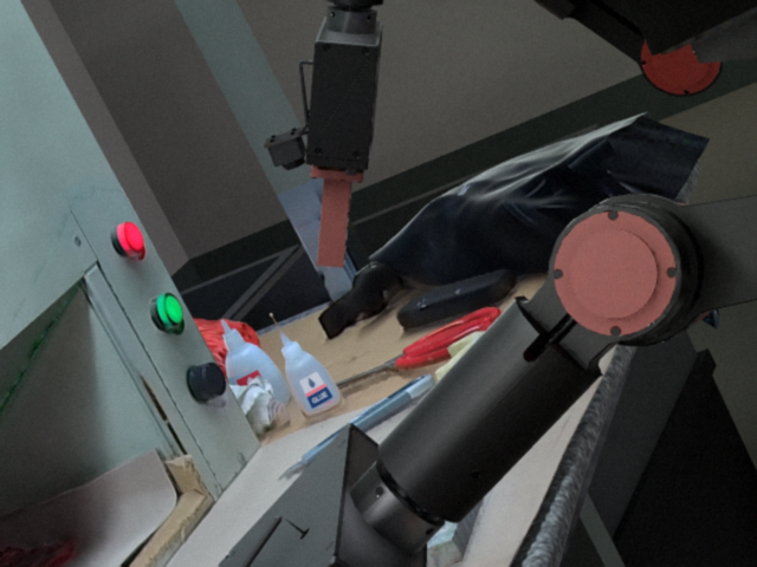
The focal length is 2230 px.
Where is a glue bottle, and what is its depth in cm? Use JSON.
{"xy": [308, 379], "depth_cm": 180.8}
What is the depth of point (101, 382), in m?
1.726
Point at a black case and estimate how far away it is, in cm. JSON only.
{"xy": [478, 289], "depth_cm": 189.5}
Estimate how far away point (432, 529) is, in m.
0.858
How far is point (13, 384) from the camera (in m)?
1.754
